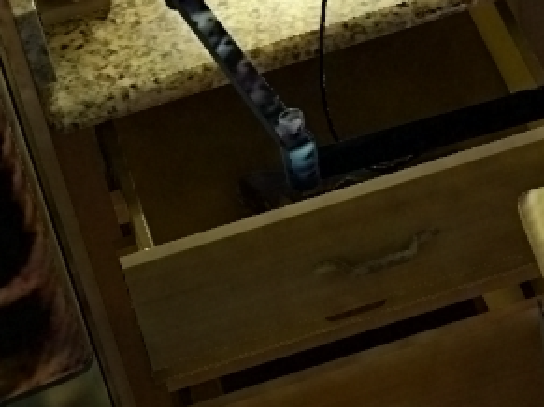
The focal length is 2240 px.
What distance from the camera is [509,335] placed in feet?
8.543

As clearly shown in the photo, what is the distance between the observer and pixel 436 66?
7.876 feet

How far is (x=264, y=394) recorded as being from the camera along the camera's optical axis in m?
2.560

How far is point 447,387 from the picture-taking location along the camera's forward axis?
2.643m

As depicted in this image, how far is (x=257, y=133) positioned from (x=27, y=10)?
1.116 ft

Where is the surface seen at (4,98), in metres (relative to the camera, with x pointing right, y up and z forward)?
(-0.237, 0.094, 1.980)

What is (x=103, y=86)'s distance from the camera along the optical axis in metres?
2.195

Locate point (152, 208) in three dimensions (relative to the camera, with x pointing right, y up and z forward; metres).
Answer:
(-0.124, -0.005, 2.324)

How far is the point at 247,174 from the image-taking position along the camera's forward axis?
230.1cm

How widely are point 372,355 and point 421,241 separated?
16.62 inches

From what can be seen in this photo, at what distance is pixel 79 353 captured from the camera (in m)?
2.235

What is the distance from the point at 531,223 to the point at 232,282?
0.295m

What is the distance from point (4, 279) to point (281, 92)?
43.5cm

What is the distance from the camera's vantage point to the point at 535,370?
2.668m

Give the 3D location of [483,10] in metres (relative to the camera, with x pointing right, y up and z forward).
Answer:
(0.222, 0.203, 2.366)

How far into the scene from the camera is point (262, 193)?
2.299 m

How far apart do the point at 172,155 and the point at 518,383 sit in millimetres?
570
